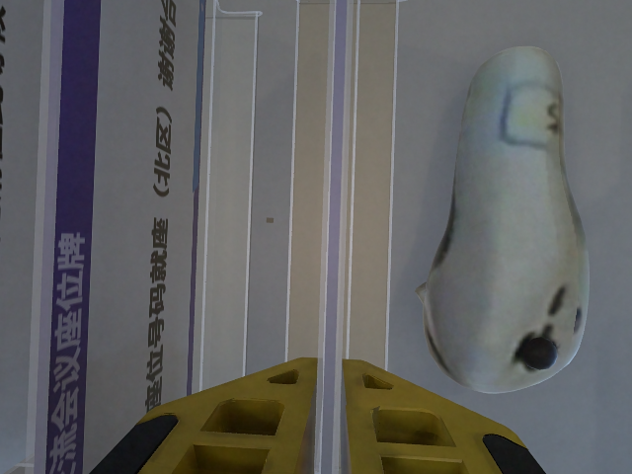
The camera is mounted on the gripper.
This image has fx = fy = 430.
Depth of pixel x=519, y=276 from the viewer? (Unit: centimetres) Answer in JSON.
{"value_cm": 15.0}
Now find how far pixel x=178, y=112 is from pixel x=560, y=118. (Unit: centimetres) Answer in JSON.
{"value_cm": 14.6}
Need the camera-distance difference: pixel x=487, y=236 minus pixel x=129, y=247. (Unit: centimetres) Answer in JSON.
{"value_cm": 2.9}
